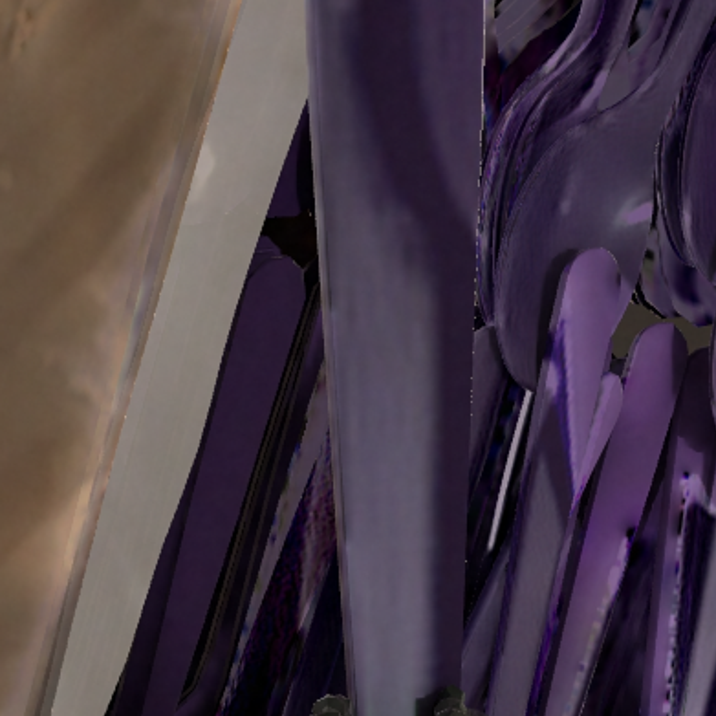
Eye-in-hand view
What's the depth to the point at (471,226)?
1. 5.6 cm
2. 8.5 cm
Answer: 2.
How far does the point at (696,226) sit from the point at (475,585)?
1. 29.6 cm
2. 7.9 cm
3. 15.3 cm
Answer: 2.
Estimate how far the point at (618,275) lies from the point at (466,326) in the physical scene.
1. 9.3 cm
2. 3.2 cm
3. 15.8 cm
4. 5.5 cm
Answer: 3.
Find the distance between the point at (429,621) and the camera.
1. 4.3 cm
2. 8.9 cm
3. 6.2 cm
Answer: 2.
Is the point at (687,564) more than 20 cm from where the picture was taken?
1. Yes
2. No
Answer: 1.
Does the point at (466,326) appear deeper in the image than the point at (475,585)?
1. No
2. Yes
Answer: 1.
If you stretched a string from the point at (687,564) straight to the point at (429,621), how long would it be?
1. 5.6 cm
2. 10.1 cm
3. 3.1 cm
4. 18.3 cm
Answer: 4.
How far is the point at (696,226) from me, looking through this camera?
1. 15.2 cm
2. 25.4 cm
3. 42.1 cm
Answer: 2.
